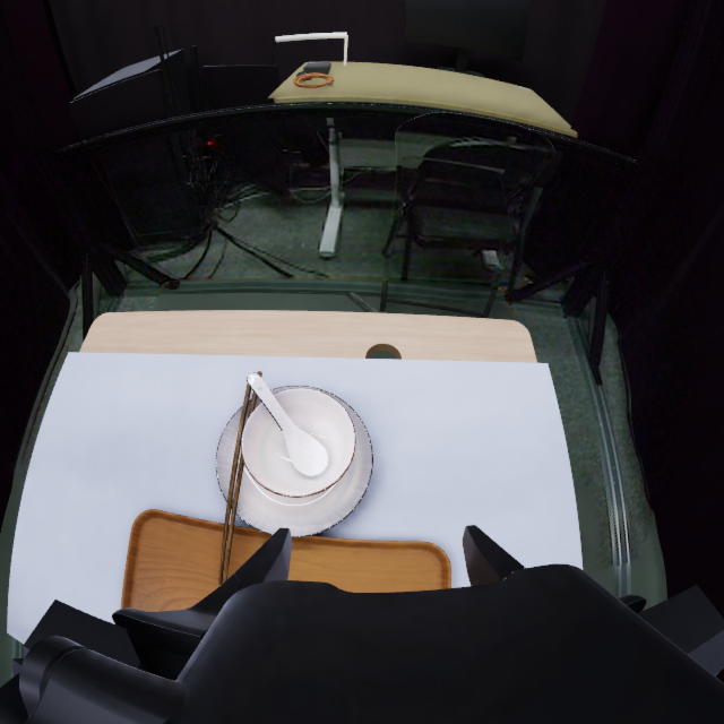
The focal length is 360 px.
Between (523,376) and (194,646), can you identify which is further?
(523,376)

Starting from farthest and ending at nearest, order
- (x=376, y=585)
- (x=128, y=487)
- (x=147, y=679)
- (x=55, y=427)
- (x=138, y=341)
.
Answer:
1. (x=138, y=341)
2. (x=55, y=427)
3. (x=128, y=487)
4. (x=376, y=585)
5. (x=147, y=679)

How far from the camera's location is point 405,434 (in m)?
0.426

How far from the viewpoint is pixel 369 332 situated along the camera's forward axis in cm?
53.7

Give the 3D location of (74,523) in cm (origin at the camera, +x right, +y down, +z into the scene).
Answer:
(-39.0, 21.8, 33.9)

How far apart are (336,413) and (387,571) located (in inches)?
7.21

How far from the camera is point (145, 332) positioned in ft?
1.756

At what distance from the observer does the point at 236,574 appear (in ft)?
0.323

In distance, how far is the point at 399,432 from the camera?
42.7cm

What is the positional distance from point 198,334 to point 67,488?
12.60 inches

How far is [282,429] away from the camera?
37.1 cm

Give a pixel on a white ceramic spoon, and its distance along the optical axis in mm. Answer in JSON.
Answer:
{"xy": [312, 454], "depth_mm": 392}

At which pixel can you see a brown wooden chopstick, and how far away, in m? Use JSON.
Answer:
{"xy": [236, 453], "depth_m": 0.372}

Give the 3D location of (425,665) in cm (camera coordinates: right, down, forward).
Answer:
(0.5, 2.2, 1.9)

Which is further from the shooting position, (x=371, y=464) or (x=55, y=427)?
(x=55, y=427)

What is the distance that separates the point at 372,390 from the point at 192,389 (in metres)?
0.246

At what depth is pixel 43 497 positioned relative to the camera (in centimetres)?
35.0

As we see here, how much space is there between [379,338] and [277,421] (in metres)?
0.222

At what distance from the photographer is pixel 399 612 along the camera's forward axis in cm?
2.7
